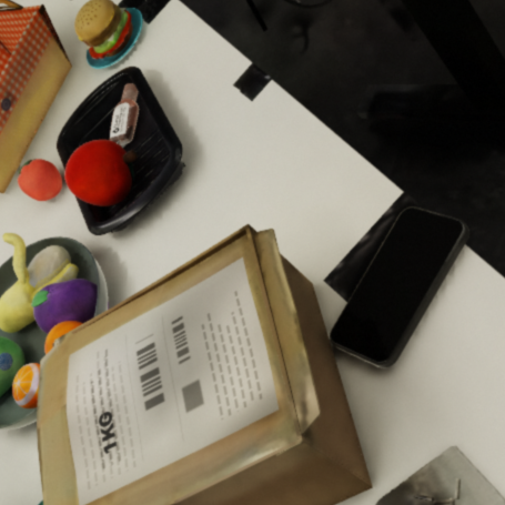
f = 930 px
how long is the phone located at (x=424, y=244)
~15.0 cm
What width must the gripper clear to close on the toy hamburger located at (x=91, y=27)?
~7.4 cm
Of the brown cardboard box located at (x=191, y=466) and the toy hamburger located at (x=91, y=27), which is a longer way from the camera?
the toy hamburger
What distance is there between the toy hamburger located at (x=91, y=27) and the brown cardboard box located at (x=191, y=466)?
~73.5 cm
